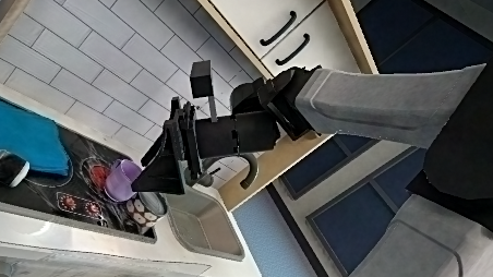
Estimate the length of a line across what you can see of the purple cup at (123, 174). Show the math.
Actual span: about 6.4 cm
Endpoints: (116, 200), (128, 160)
Span in pixels = sqrt((128 - 116)^2 + (200 - 160)^2) = 42 px
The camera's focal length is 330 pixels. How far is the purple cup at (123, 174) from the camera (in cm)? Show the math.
Depth = focal length * actual span / span in pixels = 330 * 6.4 / 42 = 50.3 cm
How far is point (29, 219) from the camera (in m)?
0.376
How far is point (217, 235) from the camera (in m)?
0.799
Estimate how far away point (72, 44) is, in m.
0.478
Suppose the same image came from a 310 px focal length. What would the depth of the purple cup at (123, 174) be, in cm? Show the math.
Depth = focal length * actual span / span in pixels = 310 * 6.4 / 42 = 47.2 cm
